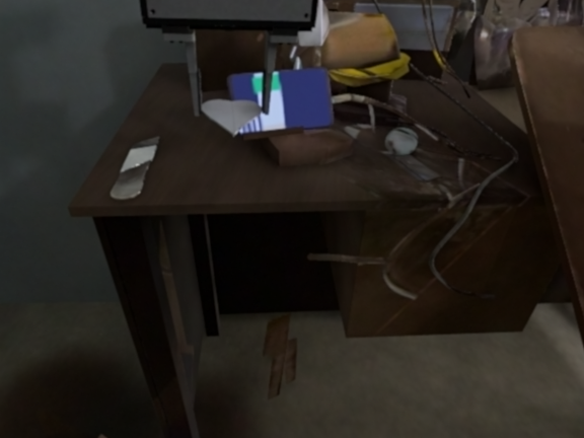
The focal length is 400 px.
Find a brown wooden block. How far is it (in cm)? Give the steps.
Location: (306, 146)
Opposite edges: (264, 148), (353, 141)
Apparent size = √((353 - 264)² + (148 - 141)²) = 89 px
Physical size ≈ 11.4 cm
Depth = focal length · physical size / apparent size = 400 · 11.4 / 89 = 51.2 cm
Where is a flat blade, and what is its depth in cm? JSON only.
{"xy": [141, 155], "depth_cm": 50.2}
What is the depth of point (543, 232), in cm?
47.5
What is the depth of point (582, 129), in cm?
44.7
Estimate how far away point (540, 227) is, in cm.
47.0
